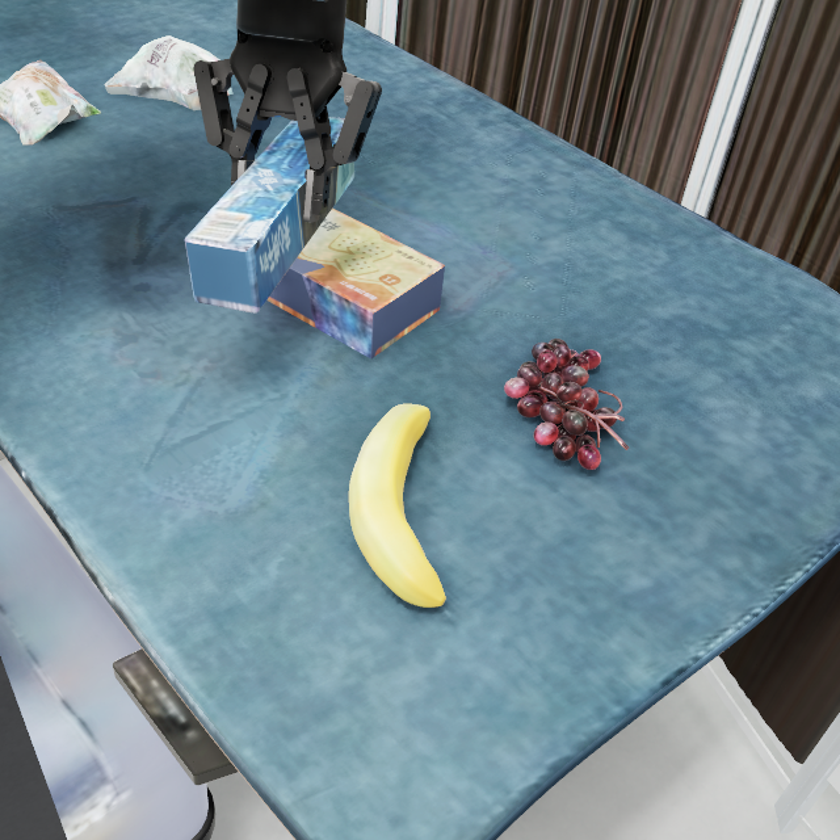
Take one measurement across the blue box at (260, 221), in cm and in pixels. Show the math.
Actual span ≈ 7.0 cm
Opposite edges: (224, 195), (301, 250)
Span in pixels = √((301 - 224)² + (250 - 195)²) = 95 px
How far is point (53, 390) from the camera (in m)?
0.754
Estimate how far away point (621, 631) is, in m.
0.639
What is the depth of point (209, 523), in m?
0.674
